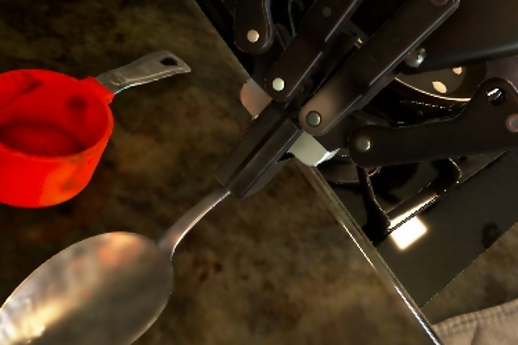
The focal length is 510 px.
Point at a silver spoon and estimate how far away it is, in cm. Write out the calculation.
Pixel: (92, 312)
Opposite edges: (89, 238), (139, 337)
Size in pixels = sqrt((139 - 89)^2 + (337 - 238)^2) = 111 px
Real size: about 3.8 cm
Distance from the camera = focal length * real size / size in pixels = 510 * 3.8 / 111 = 17.5 cm
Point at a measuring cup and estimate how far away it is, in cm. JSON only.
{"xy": [9, 121], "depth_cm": 23.6}
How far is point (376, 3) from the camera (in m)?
0.168
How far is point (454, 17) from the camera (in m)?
0.161
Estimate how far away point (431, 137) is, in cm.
16.3
